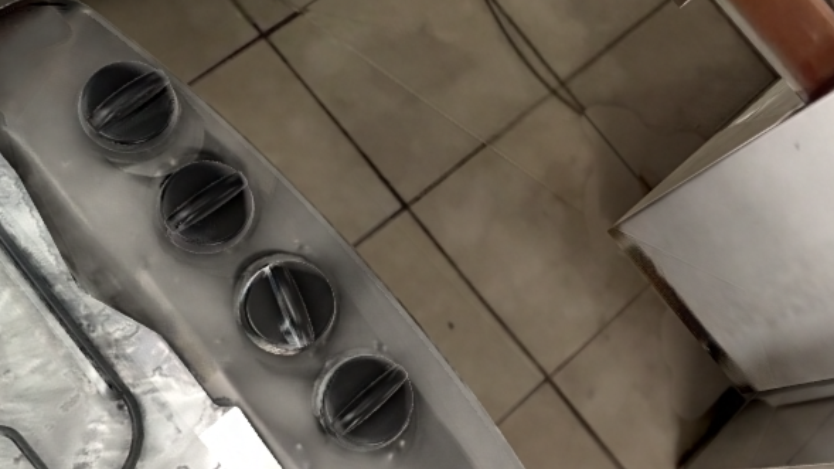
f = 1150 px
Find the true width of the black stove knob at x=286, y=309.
around 51 millimeters
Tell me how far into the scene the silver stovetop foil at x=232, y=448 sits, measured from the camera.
around 592 millimeters
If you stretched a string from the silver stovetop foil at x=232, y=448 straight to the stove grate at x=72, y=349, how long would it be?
around 94 millimeters
